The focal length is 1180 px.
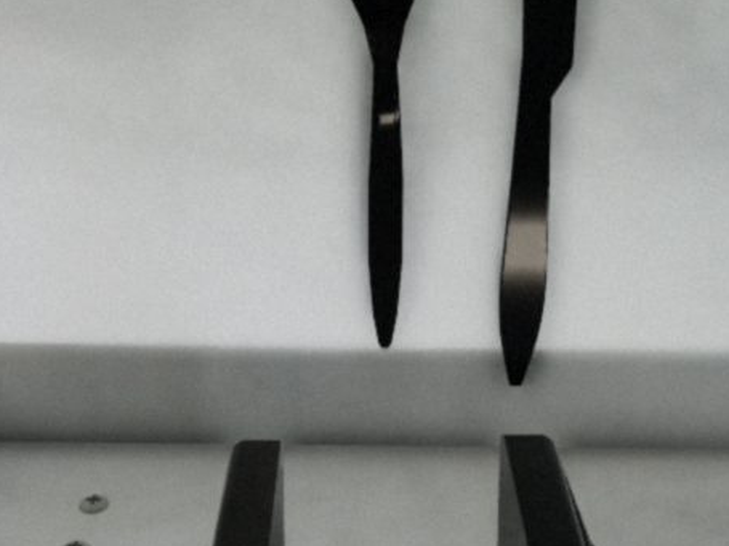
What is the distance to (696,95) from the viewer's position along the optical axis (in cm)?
32.1

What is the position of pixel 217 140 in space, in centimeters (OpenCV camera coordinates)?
(-4.1, -3.7, 32.9)

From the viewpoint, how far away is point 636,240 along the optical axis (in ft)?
1.111

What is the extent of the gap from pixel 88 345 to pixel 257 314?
2.02 inches

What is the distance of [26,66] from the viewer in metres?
0.321

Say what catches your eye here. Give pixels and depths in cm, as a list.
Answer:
- black knife [551,13]: 30.9 cm

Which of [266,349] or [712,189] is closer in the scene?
[712,189]

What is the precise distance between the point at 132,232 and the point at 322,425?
0.271 ft

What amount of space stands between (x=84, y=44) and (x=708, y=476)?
0.218 m

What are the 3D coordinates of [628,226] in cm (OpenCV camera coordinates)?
(7.6, -1.3, 33.7)

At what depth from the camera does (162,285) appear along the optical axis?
0.347m

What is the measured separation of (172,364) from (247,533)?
232 mm

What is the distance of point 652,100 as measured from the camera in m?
0.322

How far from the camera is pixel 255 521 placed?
0.132 meters

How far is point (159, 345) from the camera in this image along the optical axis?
0.355 metres

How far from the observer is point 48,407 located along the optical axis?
36.4 cm
